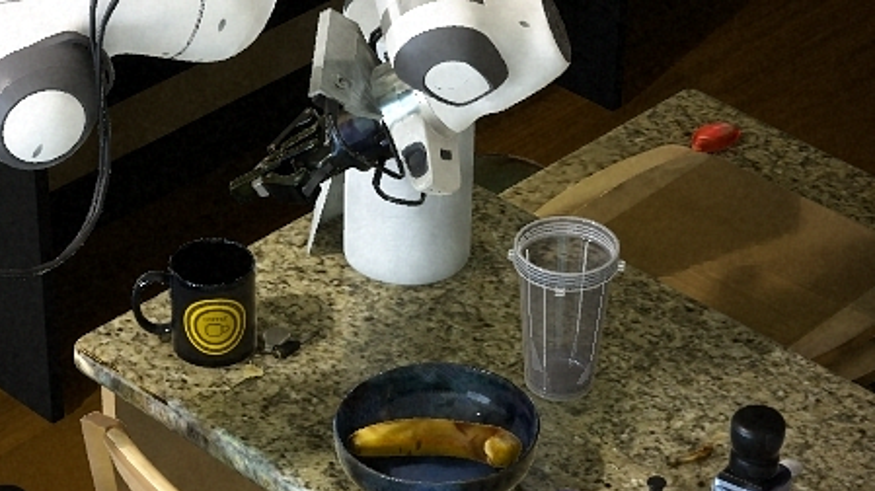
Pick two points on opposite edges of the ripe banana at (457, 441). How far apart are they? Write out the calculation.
True span ≈ 15.6 cm
Edges: (352, 433), (522, 447)
Apparent span = √((522 − 352)² + (447 − 433)²) = 171 px
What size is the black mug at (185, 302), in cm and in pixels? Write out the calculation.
True span ≈ 12.1 cm
Edges: (133, 302), (257, 302)
Apparent span = 257 − 133 = 124 px
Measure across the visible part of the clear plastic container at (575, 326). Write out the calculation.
True span ≈ 17.4 cm
Edges: (561, 216), (584, 395)
Apparent span = √((584 − 561)² + (395 − 216)²) = 180 px
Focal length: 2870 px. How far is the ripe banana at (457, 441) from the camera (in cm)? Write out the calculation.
Distance = focal length × true span ÷ apparent span = 2870 × 15.6 ÷ 171 = 261.8 cm
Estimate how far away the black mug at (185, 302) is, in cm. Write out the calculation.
Distance = focal length × true span ÷ apparent span = 2870 × 12.1 ÷ 124 = 280.1 cm
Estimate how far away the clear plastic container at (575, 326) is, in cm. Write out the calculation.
Distance = focal length × true span ÷ apparent span = 2870 × 17.4 ÷ 180 = 277.4 cm
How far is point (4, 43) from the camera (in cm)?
228.8
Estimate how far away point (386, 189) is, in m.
2.832
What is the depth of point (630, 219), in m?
3.153
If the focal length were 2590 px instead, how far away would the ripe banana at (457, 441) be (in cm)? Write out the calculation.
Distance = focal length × true span ÷ apparent span = 2590 × 15.6 ÷ 171 = 236.3 cm
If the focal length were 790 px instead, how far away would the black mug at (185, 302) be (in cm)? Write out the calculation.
Distance = focal length × true span ÷ apparent span = 790 × 12.1 ÷ 124 = 77.1 cm
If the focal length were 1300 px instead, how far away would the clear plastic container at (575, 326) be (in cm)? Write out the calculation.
Distance = focal length × true span ÷ apparent span = 1300 × 17.4 ÷ 180 = 125.7 cm
